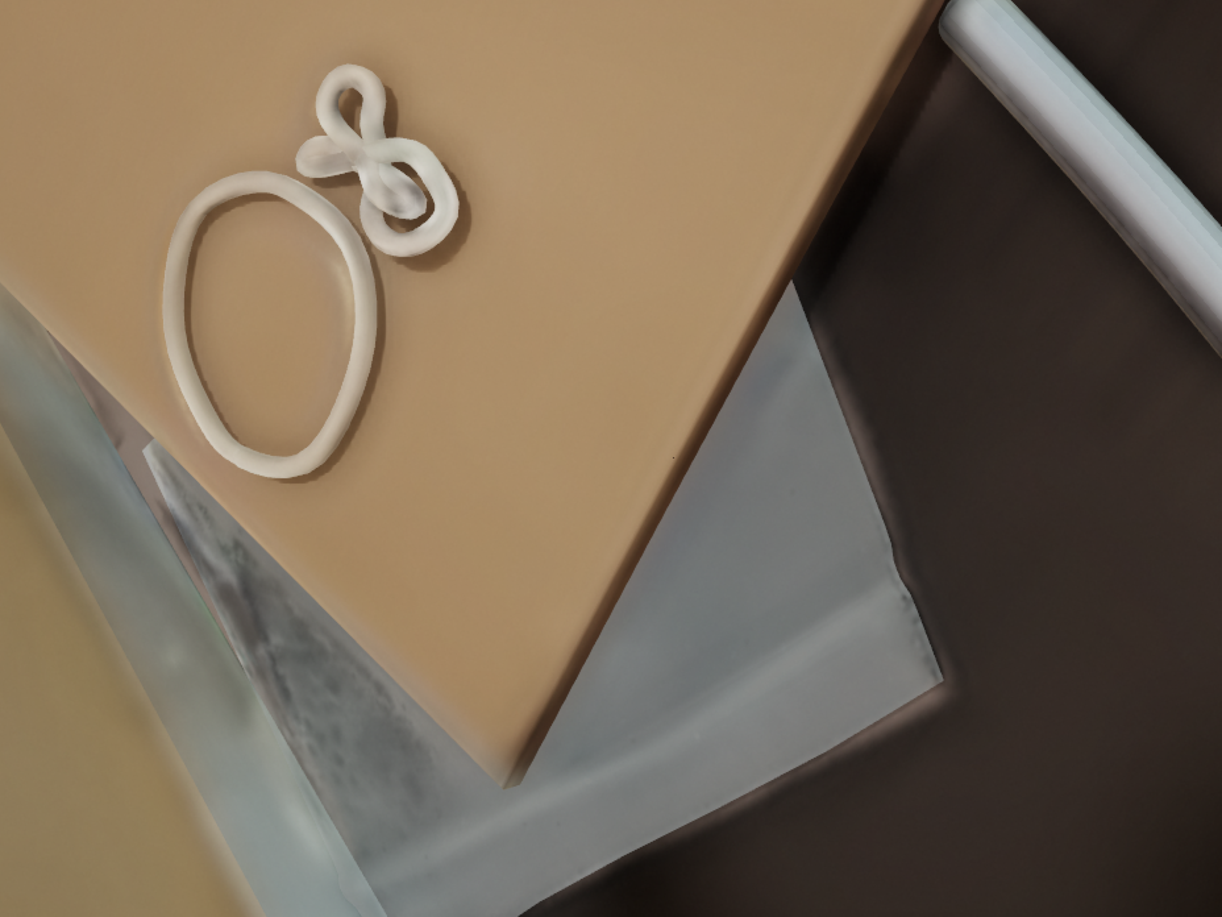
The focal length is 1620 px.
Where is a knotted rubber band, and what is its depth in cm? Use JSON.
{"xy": [390, 183], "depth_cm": 21.0}
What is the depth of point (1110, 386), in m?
0.17
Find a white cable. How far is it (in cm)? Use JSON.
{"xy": [1122, 177], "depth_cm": 15.5}
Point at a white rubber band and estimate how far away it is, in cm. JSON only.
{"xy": [174, 310], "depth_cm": 24.8}
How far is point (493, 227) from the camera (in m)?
0.21
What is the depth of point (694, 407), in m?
0.19
